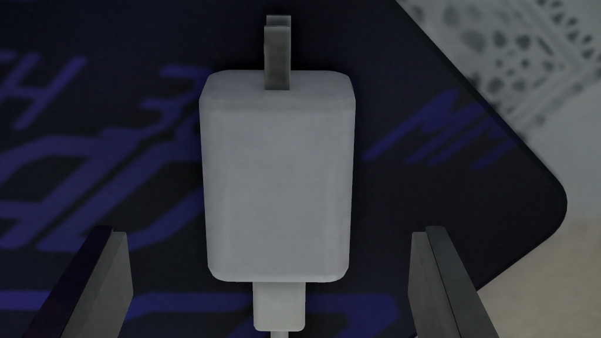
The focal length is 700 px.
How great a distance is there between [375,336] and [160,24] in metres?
0.122

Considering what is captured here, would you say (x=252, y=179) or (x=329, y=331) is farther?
(x=329, y=331)

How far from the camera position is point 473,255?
0.220 metres

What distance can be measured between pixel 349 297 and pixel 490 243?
48 mm

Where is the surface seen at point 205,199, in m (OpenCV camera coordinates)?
(-0.025, 0.008, 0.185)

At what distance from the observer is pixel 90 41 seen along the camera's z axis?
7.56 inches

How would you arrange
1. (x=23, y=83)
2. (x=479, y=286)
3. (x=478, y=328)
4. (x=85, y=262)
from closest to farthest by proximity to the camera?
1. (x=478, y=328)
2. (x=85, y=262)
3. (x=23, y=83)
4. (x=479, y=286)

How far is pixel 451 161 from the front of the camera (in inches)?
8.13

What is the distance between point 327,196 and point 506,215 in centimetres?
6.6

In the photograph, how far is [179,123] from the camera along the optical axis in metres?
0.202

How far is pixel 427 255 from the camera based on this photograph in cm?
14.9

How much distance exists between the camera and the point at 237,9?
18.8 centimetres

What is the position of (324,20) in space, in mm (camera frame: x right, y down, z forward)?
(6, -40, 189)

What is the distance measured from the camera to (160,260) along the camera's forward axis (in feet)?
0.725

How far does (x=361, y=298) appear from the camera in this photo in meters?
0.227

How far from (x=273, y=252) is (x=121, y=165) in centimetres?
5.5

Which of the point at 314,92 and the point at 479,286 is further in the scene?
the point at 479,286
